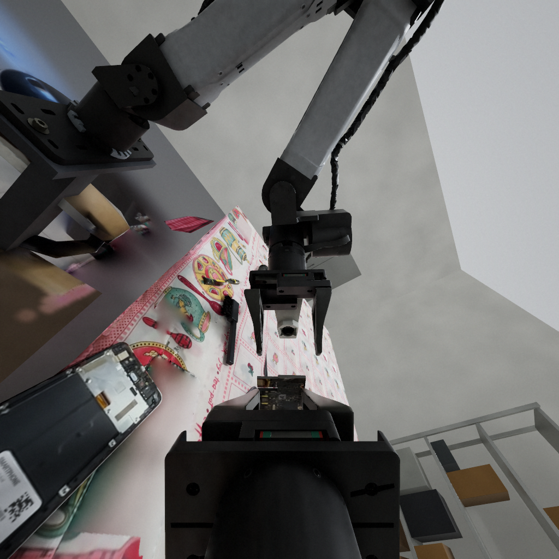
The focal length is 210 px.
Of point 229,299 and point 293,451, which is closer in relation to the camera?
point 293,451

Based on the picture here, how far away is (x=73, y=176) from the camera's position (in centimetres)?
24.9

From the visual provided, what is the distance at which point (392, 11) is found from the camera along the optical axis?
208mm

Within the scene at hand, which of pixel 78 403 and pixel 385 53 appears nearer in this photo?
pixel 78 403

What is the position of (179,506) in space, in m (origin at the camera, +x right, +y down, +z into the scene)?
(-0.043, 0.097, 0.090)

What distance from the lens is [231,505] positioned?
7.8 centimetres

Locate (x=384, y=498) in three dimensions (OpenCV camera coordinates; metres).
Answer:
(0.045, 0.093, 0.090)

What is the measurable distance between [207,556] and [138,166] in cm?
45.5

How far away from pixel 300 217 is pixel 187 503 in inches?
11.49

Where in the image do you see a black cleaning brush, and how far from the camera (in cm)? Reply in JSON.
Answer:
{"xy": [231, 310], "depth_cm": 39.1}

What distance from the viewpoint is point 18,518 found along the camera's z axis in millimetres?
117

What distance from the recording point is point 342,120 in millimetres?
255

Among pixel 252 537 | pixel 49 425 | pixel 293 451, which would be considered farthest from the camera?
pixel 49 425

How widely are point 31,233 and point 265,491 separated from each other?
0.54 meters

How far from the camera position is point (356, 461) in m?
0.09

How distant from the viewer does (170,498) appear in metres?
0.09

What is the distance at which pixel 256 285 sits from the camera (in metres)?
0.30

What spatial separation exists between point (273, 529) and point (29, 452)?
0.17 m
